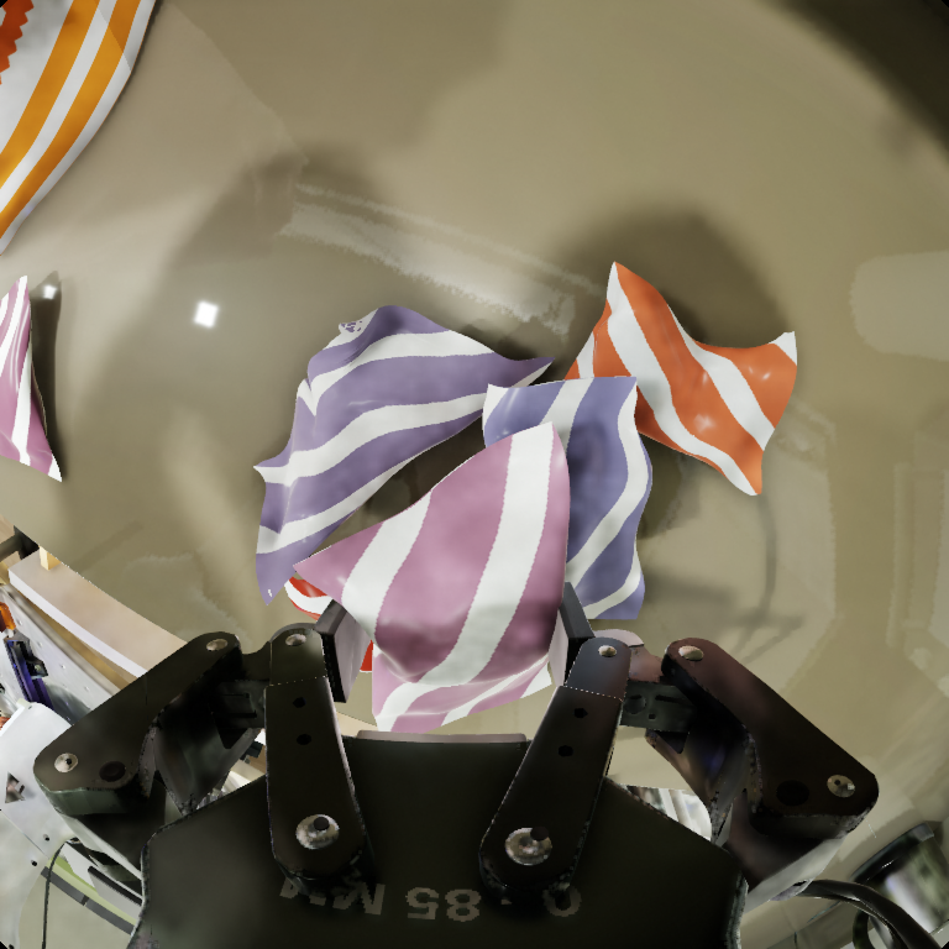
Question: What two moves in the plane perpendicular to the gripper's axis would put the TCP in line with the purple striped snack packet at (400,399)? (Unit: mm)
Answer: left by 19, then up by 64

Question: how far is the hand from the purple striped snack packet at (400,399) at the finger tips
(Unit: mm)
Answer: 68

